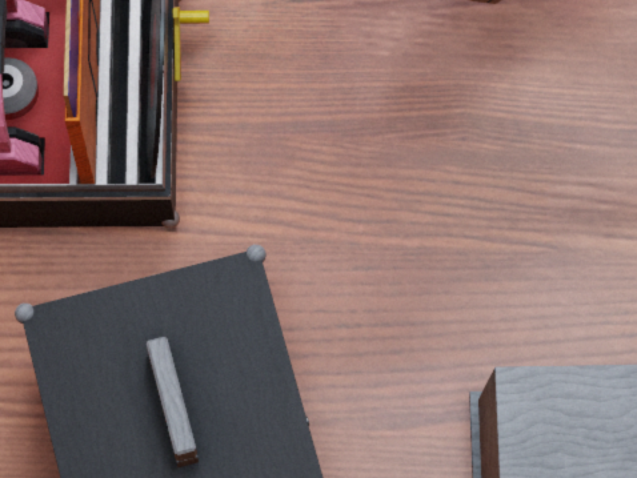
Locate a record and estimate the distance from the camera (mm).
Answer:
[160,4], 1422 mm

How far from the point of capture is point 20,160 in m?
1.494

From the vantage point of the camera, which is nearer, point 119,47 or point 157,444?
point 157,444

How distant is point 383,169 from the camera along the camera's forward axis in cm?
153.9

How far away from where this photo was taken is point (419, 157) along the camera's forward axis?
1.542 m

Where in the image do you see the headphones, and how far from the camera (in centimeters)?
[15,17], 152.5 centimeters

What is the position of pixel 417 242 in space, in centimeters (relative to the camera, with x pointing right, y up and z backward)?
(6.1, -0.2, -152.2)

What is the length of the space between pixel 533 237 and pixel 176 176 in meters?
0.225

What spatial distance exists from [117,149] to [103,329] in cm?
18.4

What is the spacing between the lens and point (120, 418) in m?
1.371

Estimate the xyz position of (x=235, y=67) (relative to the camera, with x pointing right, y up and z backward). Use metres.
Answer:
(-0.053, 0.109, -1.565)

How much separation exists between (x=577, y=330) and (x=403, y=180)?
0.145 m

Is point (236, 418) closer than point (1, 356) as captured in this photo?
Yes

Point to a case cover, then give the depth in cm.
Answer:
[136, 394], 137.6 cm

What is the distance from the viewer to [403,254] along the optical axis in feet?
4.983

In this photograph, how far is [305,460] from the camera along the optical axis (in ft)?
4.470

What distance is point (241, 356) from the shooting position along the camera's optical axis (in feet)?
4.541

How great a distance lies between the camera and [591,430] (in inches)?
54.73

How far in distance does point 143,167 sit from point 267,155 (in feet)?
0.263

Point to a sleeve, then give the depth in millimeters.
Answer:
(85, 125), 1428 millimeters

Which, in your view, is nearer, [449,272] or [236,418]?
[236,418]
